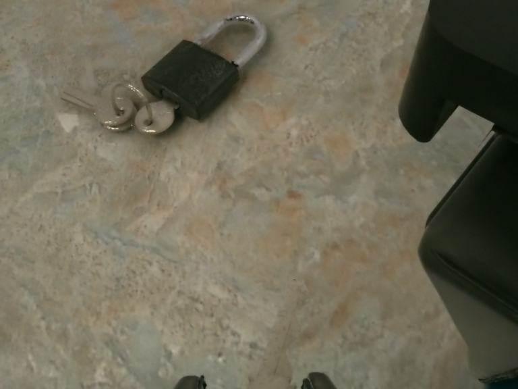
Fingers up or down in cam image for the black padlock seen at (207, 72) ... up
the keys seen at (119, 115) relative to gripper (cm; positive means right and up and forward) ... [-5.7, 0.3, 15.7]
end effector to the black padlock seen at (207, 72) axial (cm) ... 16.1
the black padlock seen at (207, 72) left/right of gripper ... left
